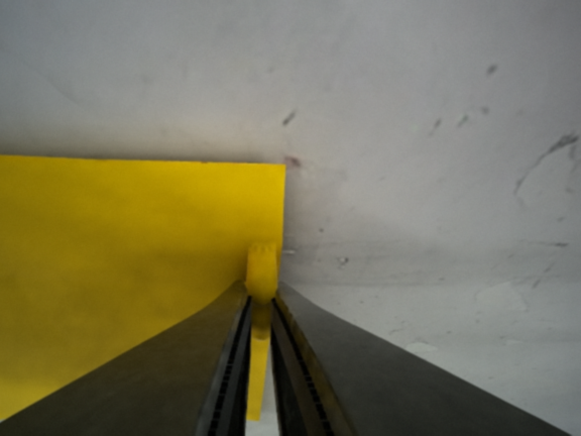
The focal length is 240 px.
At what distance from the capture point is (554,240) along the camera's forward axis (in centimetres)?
9.9

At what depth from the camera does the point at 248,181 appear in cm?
5.8

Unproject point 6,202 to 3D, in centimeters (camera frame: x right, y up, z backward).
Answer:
(-8.0, 0.4, -5.5)

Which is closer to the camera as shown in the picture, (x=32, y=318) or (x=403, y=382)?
(x=403, y=382)

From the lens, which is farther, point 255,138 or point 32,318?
point 32,318

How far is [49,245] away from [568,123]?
0.495 feet

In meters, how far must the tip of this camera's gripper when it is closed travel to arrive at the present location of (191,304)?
0.031

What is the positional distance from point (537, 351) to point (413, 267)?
0.114 m

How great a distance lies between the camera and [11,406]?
13.6 cm

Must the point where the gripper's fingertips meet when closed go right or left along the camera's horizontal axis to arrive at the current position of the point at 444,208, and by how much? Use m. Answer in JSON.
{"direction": "right", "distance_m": 0.059}

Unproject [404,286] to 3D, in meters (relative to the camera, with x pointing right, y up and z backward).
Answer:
(0.044, -0.028, -0.106)

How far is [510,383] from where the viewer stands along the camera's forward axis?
17.8cm

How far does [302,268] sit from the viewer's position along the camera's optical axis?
9.3cm

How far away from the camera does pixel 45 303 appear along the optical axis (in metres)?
0.084

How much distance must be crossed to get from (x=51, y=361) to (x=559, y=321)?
0.834ft

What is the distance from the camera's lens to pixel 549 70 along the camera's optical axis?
0.064 m

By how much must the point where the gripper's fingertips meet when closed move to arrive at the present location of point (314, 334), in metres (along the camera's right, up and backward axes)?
(0.015, 0.008, 0.046)

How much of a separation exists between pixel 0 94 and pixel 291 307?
0.275ft

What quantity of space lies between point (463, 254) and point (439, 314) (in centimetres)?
3.8

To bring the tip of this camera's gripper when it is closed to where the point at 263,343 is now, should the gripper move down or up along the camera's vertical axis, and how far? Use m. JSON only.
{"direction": "down", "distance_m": 0.035}

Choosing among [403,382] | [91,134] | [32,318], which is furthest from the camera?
[32,318]

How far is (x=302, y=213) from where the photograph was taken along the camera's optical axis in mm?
78

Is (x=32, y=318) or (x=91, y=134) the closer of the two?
(x=91, y=134)

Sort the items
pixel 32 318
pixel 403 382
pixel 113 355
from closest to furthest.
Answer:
1. pixel 403 382
2. pixel 32 318
3. pixel 113 355

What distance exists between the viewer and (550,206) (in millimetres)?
89

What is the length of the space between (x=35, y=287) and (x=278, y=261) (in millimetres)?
95

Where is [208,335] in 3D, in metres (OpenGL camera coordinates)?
(-0.014, -0.019, -0.036)
